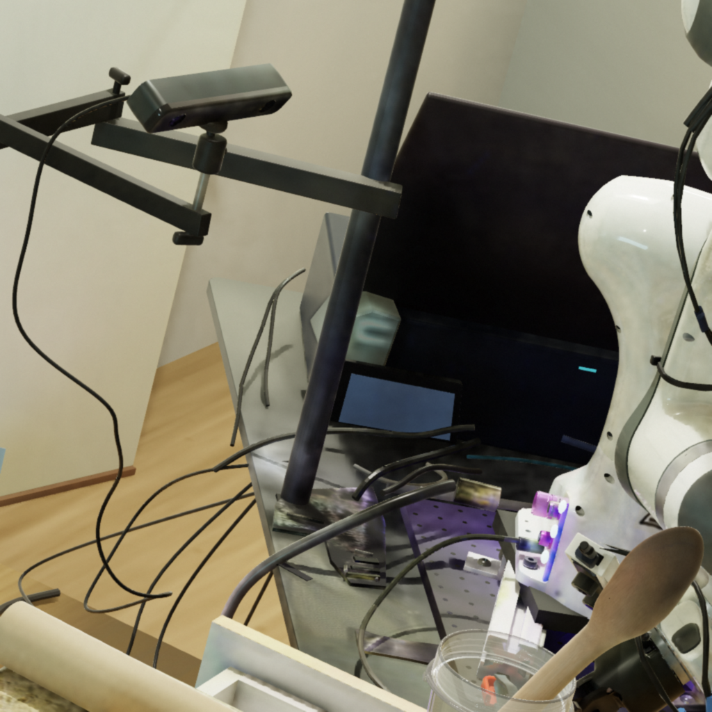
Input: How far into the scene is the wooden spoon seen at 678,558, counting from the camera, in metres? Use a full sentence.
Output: From the lens, the wooden spoon seen at 678,558 is about 1.83 meters away.
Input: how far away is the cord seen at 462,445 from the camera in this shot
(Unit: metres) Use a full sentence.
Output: The estimated depth of the cord seen at 462,445 from the camera is 2.80 meters.
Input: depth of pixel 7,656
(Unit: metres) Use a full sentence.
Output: From the lens, pixel 7,656 is about 2.09 meters away.
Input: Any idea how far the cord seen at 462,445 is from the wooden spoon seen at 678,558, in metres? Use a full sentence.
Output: The estimated distance from the wooden spoon seen at 678,558 to the cord seen at 462,445 is 0.97 meters.
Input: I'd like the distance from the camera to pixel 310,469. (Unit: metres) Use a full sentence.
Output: Pixel 310,469 is at a depth of 2.78 meters.
